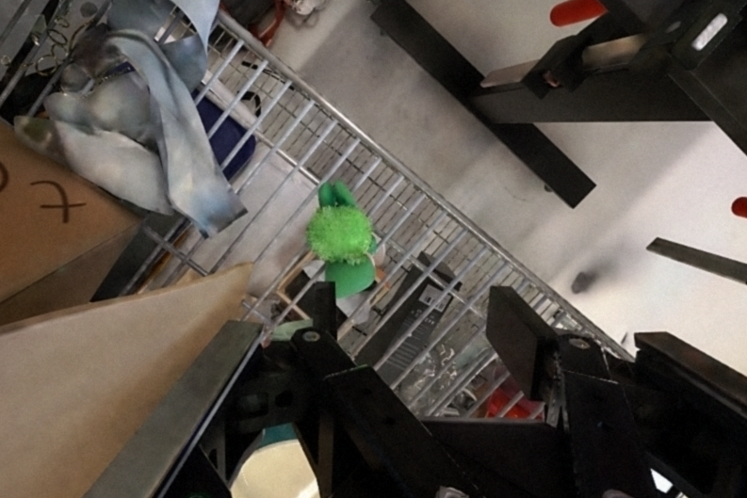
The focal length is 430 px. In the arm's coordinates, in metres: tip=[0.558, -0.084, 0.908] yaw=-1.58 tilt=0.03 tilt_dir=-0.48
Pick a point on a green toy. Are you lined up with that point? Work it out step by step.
Green toy: pixel (344, 251)
Where the gripper would land: (338, 146)
Error right in the picture: about -0.020 m
Error up in the picture: about -0.015 m
Picture right, in the arm's axes = (cos(yaw), sin(yaw)) = (cos(-1.58), sin(-1.58)) = (-0.009, -1.000)
Picture up, in the arm's axes = (-sin(yaw), cos(yaw)) = (1.000, -0.009)
Move = error right * picture right + error up * picture up = -0.020 * (-0.009, -1.000) + (-0.015) * (1.000, -0.009) = (-0.015, 0.020) m
New position = tip + move = (0.558, -0.084) + (-0.015, 0.020) = (0.543, -0.064) m
Length of the move = sqrt((-0.015)^2 + 0.020^2) = 0.025 m
Lined up (within 0.02 m)? 0.025 >= 0.02, so no
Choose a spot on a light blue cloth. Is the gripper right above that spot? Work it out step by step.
Light blue cloth: pixel (174, 128)
Where the gripper would land: (338, 146)
Error right in the picture: about -0.128 m
Error up in the picture: about 0.061 m
Picture right, in the arm's axes = (cos(yaw), sin(yaw)) = (cos(-1.58), sin(-1.58)) = (-0.009, -1.000)
Picture up, in the arm's axes = (-sin(yaw), cos(yaw)) = (1.000, -0.009)
Move = error right * picture right + error up * picture up = -0.128 * (-0.009, -1.000) + 0.061 * (1.000, -0.009) = (0.062, 0.127) m
New position = tip + move = (0.558, -0.084) + (0.062, 0.127) = (0.620, 0.043) m
Length of the move = sqrt(0.062^2 + 0.127^2) = 0.141 m
Lined up (within 0.02 m)? 0.141 >= 0.02, so no
